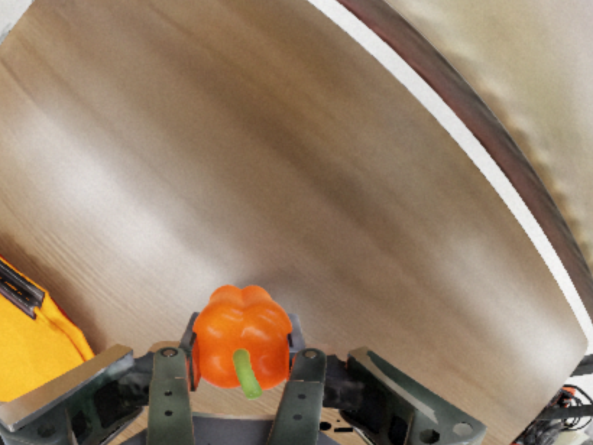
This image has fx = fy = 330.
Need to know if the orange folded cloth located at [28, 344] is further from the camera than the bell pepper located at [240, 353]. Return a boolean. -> true
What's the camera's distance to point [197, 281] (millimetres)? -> 199 mm from the camera.
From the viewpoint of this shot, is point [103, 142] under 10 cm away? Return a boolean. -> false
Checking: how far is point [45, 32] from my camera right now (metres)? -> The depth is 0.155 m.
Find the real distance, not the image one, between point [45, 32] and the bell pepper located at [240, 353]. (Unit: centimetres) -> About 23.7 cm.
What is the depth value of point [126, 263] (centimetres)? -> Close to 19.1 cm.
